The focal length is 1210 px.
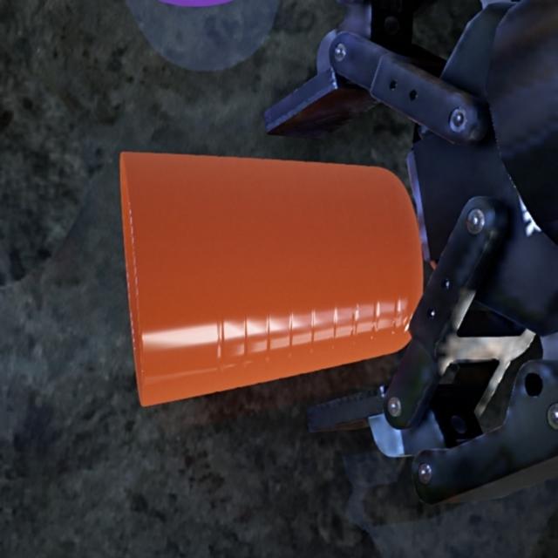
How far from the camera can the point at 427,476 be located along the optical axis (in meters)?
0.307

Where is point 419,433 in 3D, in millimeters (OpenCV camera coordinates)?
(37, 41, 318)

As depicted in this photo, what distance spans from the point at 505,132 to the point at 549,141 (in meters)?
0.012

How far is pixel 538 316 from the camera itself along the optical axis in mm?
282

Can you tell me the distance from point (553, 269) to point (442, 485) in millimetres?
63

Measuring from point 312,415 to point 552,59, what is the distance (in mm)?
141

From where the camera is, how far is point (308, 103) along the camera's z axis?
0.356m

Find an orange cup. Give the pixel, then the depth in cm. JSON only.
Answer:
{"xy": [233, 230], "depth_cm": 33.6}

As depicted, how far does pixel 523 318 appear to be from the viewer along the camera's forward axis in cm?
28.7

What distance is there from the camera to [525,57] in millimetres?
254

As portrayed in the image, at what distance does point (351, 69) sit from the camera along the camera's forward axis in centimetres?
33.5

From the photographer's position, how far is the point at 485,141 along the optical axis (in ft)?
0.973

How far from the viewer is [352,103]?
360mm

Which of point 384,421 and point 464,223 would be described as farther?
point 384,421

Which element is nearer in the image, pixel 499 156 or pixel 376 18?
pixel 499 156

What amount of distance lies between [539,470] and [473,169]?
7.5cm

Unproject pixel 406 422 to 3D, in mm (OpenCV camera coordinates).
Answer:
(33, 37, 314)

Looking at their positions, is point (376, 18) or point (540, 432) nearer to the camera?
point (540, 432)
